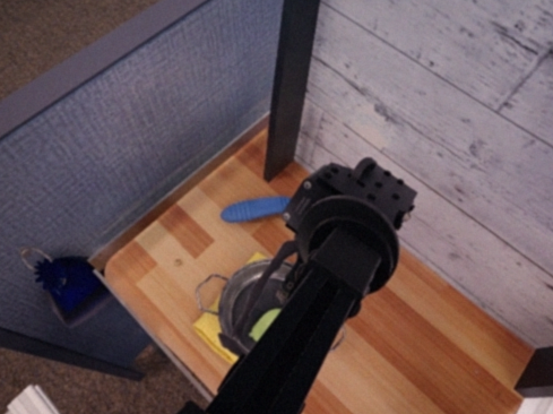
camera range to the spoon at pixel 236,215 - 44.5 centimetres.
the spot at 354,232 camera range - 18.7 centimetres.
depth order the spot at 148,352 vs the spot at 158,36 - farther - The spot at 148,352.
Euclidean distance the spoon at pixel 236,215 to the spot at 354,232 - 27.0 centimetres.
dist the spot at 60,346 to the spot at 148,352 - 38.8 centimetres.
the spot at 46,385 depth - 85.5 centimetres.
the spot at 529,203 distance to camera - 28.4 centimetres.
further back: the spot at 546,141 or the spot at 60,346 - The spot at 60,346.
